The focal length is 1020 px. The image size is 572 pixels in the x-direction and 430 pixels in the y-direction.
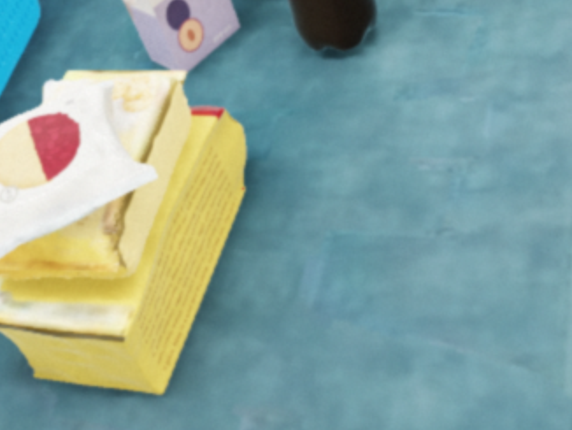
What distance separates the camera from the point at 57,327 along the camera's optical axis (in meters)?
0.547

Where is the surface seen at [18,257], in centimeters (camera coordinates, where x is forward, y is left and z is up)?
(54.7, 14.3, -2.3)

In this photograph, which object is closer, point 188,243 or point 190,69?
point 188,243

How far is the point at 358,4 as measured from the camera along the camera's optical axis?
2.343 feet

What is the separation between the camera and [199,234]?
62.3 centimetres

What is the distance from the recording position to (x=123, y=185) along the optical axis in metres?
0.514

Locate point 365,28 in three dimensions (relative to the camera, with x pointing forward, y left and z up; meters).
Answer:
(0.730, -0.057, 0.133)

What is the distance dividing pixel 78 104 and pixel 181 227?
10.1 cm

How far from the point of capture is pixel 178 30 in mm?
752

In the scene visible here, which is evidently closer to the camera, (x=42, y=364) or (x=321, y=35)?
(x=42, y=364)

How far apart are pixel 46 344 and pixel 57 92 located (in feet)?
0.495

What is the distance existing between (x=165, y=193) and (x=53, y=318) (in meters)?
0.097

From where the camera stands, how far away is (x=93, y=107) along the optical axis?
0.542 meters

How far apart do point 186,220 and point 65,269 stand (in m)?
0.094

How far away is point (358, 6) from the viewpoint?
28.15 inches

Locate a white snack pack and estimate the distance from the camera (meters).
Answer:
(92, 164), 0.512 meters

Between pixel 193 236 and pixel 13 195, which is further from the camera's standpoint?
pixel 193 236

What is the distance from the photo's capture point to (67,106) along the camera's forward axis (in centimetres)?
54.6
